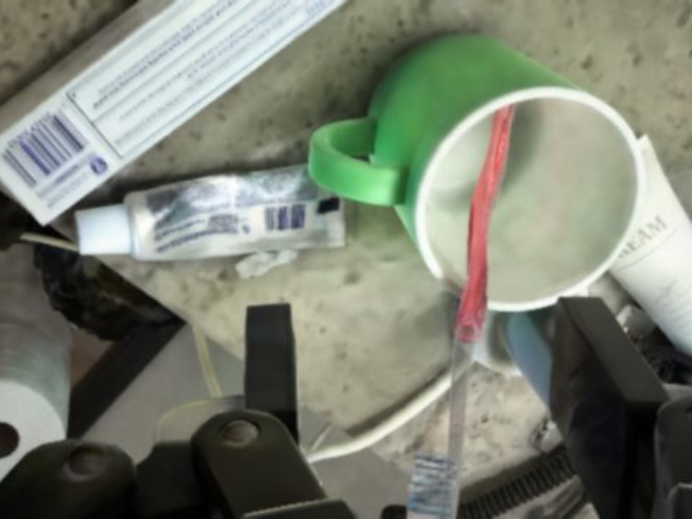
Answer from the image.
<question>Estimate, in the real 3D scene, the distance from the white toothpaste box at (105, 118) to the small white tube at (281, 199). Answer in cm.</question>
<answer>7.8 centimetres.</answer>
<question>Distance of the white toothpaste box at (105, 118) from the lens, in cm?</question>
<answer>35.6 centimetres.</answer>
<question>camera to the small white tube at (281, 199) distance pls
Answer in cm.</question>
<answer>40.5 centimetres.</answer>
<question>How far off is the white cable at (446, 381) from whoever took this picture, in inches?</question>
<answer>18.1 inches.</answer>
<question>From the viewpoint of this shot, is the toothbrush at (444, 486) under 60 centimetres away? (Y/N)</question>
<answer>Y.</answer>
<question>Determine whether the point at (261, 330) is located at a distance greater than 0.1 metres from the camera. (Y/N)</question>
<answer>Y.</answer>
